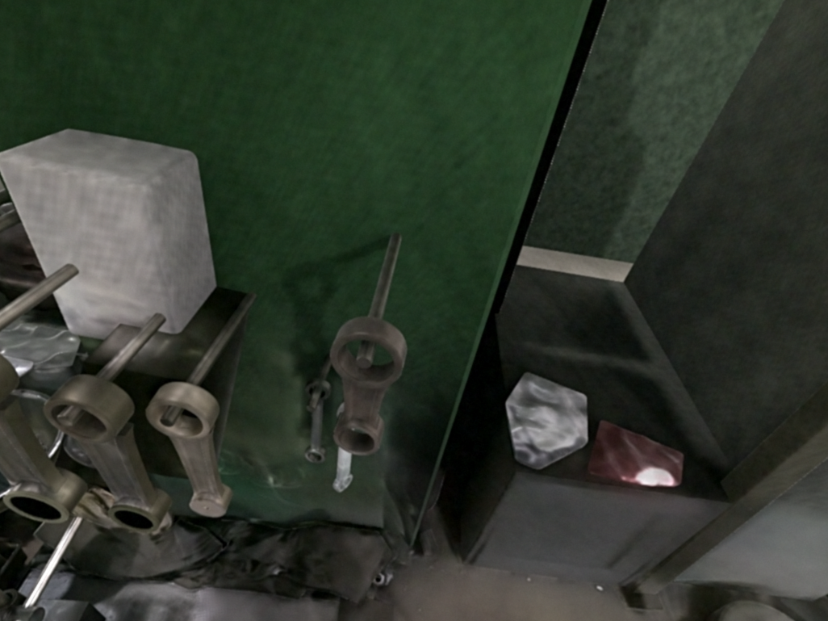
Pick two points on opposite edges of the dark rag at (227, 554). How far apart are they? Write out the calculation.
Real span ≈ 8.5 cm
Endpoints: (225, 587), (231, 520)
Span in the image = √((231 − 225)² + (587 − 520)²) = 67 px
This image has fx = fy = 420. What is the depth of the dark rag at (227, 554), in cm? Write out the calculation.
Depth = focal length × real span / span in the image = 420 × 8.5 / 67 = 53.3 cm
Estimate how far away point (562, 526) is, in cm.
51.5
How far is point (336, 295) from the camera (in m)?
0.348
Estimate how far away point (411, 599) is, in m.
0.567
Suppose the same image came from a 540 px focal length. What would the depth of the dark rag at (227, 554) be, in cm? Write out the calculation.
Depth = focal length × real span / span in the image = 540 × 8.5 / 67 = 68.5 cm
